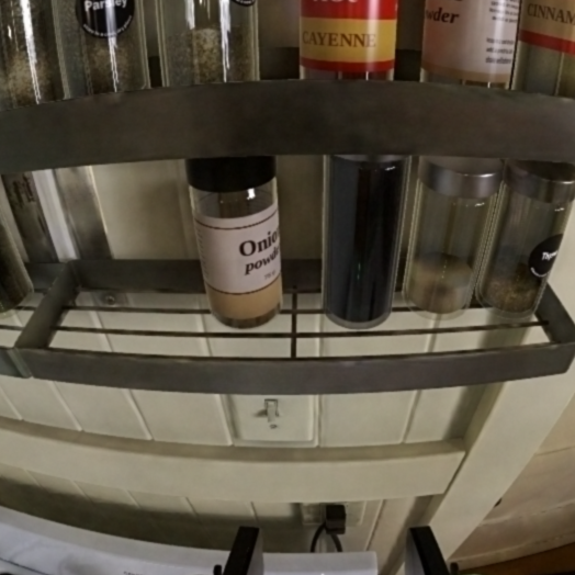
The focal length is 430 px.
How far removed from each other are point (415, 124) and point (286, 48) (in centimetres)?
9.5

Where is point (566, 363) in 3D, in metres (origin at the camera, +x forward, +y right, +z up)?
(0.198, 0.151, -0.046)

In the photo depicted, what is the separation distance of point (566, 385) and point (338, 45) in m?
0.34

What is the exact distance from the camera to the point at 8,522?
0.47m

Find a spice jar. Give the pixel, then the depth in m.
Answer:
(451, 220), 0.193 m

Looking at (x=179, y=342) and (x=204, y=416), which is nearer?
(x=179, y=342)

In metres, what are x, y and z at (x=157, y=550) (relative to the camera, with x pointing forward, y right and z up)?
(0.469, -0.173, -0.340)

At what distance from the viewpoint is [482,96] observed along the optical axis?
0.382ft

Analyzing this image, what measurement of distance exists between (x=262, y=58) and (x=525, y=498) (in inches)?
41.03

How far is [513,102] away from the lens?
117mm

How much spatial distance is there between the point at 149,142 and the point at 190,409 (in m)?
0.29

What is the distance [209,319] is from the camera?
0.984 feet

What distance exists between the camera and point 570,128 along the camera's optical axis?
4.73 inches

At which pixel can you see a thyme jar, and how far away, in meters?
(527, 252), 0.200 meters

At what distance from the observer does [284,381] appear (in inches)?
8.04

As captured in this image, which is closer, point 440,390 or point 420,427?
point 440,390

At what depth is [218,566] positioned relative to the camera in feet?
0.36

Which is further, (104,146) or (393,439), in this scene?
(393,439)

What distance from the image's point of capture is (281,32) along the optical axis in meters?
0.18
